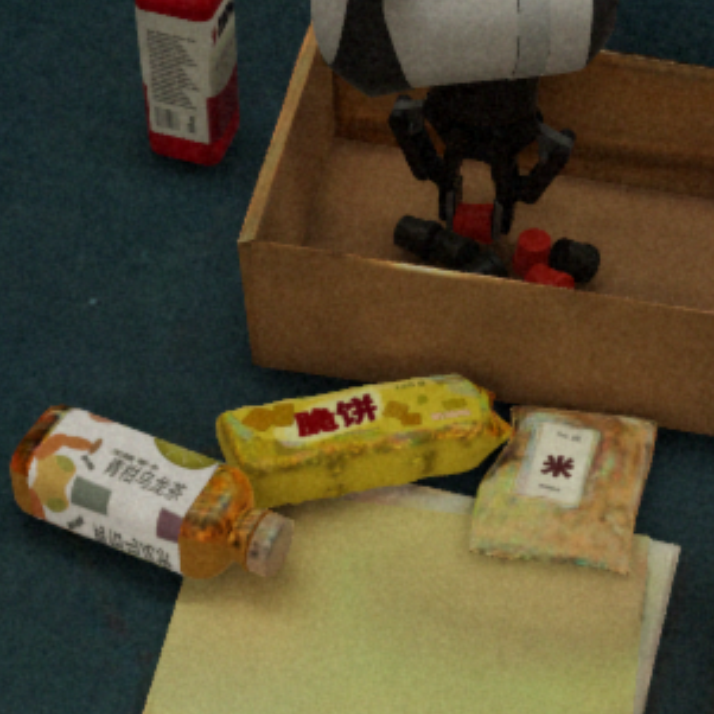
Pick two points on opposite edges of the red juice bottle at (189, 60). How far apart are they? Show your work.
True size ≈ 7.3 cm
Edge pixels: (140, 64), (237, 57)
Size in the image = √((237 − 140)² + (64 − 57)²) = 97 px
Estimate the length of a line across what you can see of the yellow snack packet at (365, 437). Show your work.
True size ≈ 6.8 cm
Edge pixels: (356, 387), (374, 488)
Size in the image = √((374 − 356)² + (488 − 387)²) = 103 px
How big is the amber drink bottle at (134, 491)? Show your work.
True size ≈ 16.3 cm
Edge pixels: (17, 446), (252, 538)
Size in the image = √((252 − 17)² + (538 − 446)²) = 252 px
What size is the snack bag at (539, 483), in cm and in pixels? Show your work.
True size ≈ 10.5 cm
Edge pixels: (484, 476), (640, 497)
Size in the image = √((640 − 484)² + (497 − 476)²) = 157 px
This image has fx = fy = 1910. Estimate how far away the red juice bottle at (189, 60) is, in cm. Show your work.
Depth = focal length × true size / size in the image = 1910 × 7.3 / 97 = 143.7 cm
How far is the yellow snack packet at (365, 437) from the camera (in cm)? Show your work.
Depth = focal length × true size / size in the image = 1910 × 6.8 / 103 = 126.1 cm
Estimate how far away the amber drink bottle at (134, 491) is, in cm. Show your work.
Depth = focal length × true size / size in the image = 1910 × 16.3 / 252 = 123.5 cm
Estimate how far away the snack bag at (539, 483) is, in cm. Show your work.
Depth = focal length × true size / size in the image = 1910 × 10.5 / 157 = 127.7 cm
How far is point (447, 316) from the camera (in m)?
1.281
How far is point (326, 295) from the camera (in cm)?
128.1
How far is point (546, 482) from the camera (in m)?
1.268
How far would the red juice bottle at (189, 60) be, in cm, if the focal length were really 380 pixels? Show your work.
Depth = focal length × true size / size in the image = 380 × 7.3 / 97 = 28.6 cm
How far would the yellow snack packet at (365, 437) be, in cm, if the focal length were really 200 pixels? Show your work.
Depth = focal length × true size / size in the image = 200 × 6.8 / 103 = 13.2 cm
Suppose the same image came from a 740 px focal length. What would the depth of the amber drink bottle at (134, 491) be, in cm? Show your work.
Depth = focal length × true size / size in the image = 740 × 16.3 / 252 = 47.9 cm
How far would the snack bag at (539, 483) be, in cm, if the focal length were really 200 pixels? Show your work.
Depth = focal length × true size / size in the image = 200 × 10.5 / 157 = 13.4 cm
